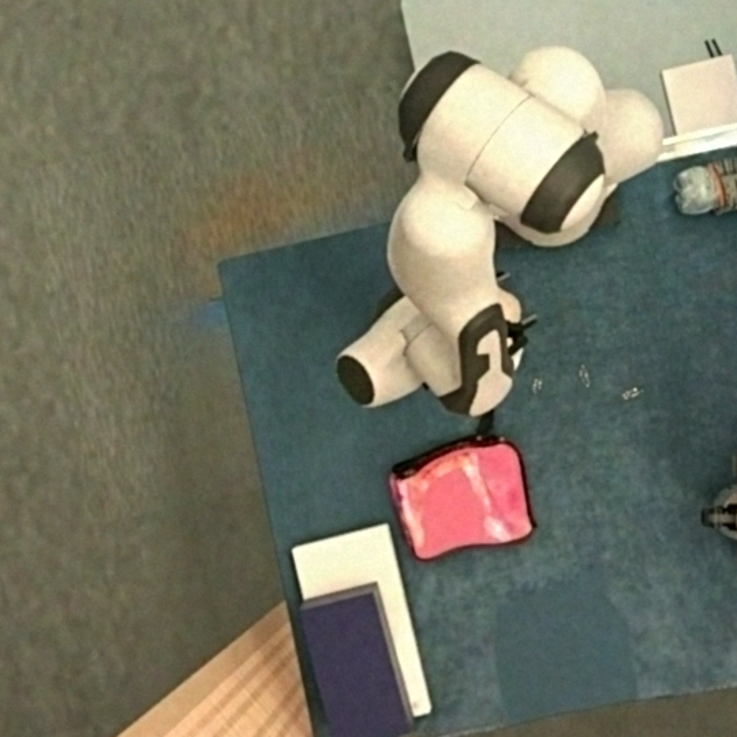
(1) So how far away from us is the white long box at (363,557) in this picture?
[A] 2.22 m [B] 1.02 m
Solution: [A] 2.22 m
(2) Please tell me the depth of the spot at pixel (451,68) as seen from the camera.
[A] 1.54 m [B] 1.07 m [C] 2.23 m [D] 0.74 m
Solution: [A] 1.54 m
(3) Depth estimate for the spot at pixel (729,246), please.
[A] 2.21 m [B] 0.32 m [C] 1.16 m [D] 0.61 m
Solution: [A] 2.21 m
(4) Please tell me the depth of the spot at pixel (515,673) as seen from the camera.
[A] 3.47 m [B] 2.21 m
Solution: [B] 2.21 m
